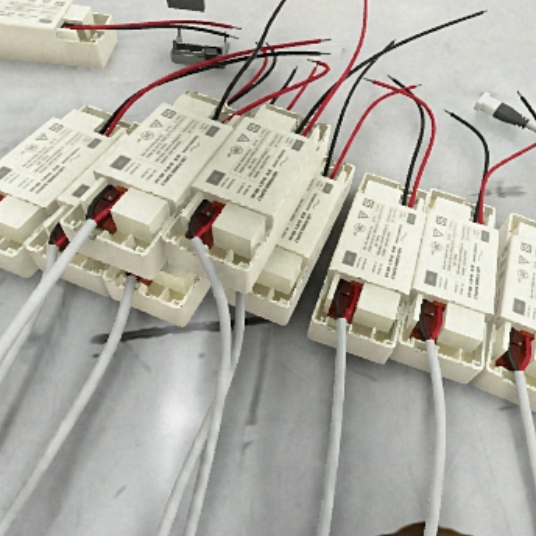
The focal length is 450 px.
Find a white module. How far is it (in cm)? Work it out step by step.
Position in the image: (53, 42)
Edges: (82, 66), (88, 6)
Apparent size = sqrt((88 - 82)^2 + (66 - 6)^2) = 60 px
True size ≈ 4.4 cm
Depth = focal length * true size / apparent size = 450 * 4.4 / 60 = 33.0 cm
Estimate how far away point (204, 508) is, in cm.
17.3
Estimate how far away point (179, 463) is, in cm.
18.1
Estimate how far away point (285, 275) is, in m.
0.210
